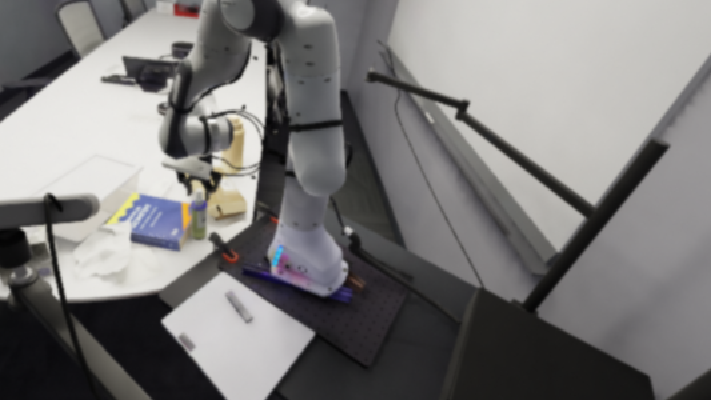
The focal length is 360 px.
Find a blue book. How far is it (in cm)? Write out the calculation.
Position in the image: (154, 224)
Opposite edges: (114, 214), (190, 228)
Apparent size = √((190 − 114)² + (228 − 214)²) = 77 px
Real size ≈ 25.1 cm
Depth = focal length × real size ÷ apparent size = 360 × 25.1 ÷ 77 = 117.4 cm
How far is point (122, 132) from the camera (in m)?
1.675
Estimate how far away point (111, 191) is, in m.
1.170
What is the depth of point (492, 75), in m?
1.576
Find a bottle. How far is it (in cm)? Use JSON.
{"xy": [198, 223], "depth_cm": 117.9}
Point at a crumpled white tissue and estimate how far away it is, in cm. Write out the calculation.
Position in the image: (112, 248)
Opposite edges: (73, 253), (130, 245)
Apparent size = √((130 − 73)² + (253 − 245)²) = 58 px
Real size ≈ 16.6 cm
Depth = focal length × real size ÷ apparent size = 360 × 16.6 ÷ 58 = 103.0 cm
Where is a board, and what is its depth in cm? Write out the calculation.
Position in the image: (231, 319)
Opposite edges: (182, 303), (281, 378)
Apparent size = √((281 − 182)² + (378 − 303)²) = 124 px
Real size ≈ 28.5 cm
Depth = focal length × real size ÷ apparent size = 360 × 28.5 ÷ 124 = 82.7 cm
